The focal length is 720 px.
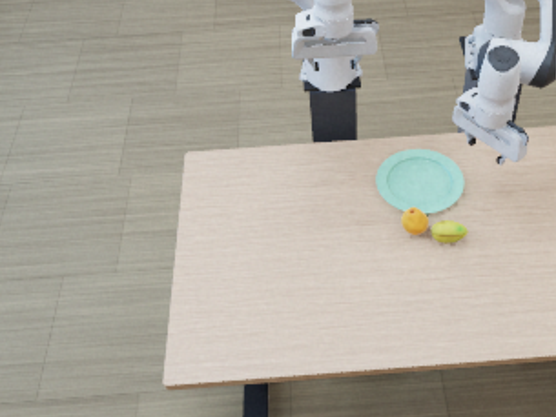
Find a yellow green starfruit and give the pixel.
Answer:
(442, 230)

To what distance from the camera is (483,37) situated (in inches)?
80.52

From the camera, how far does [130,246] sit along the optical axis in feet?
9.335

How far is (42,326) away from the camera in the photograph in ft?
8.675

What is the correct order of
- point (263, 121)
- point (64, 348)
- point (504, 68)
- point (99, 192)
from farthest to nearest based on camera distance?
point (263, 121), point (99, 192), point (64, 348), point (504, 68)

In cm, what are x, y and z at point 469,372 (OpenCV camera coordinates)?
(63.3, 54.3, 236.3)

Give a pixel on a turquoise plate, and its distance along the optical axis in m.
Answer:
(414, 188), 2.004 m

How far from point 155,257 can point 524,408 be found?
1429 millimetres

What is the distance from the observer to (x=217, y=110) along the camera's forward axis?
3.320 meters

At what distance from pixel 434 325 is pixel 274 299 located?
400 mm

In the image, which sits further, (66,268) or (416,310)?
(66,268)

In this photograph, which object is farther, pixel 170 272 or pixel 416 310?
pixel 170 272

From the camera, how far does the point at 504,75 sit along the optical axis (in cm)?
151.1

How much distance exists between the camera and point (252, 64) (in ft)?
11.533

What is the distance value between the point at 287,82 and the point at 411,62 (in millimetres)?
606

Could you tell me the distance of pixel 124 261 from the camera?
9.191ft

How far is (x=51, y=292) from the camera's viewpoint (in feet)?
8.987

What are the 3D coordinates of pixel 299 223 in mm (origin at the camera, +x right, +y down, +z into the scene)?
(60, 39, 1968)

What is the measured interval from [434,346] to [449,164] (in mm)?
586
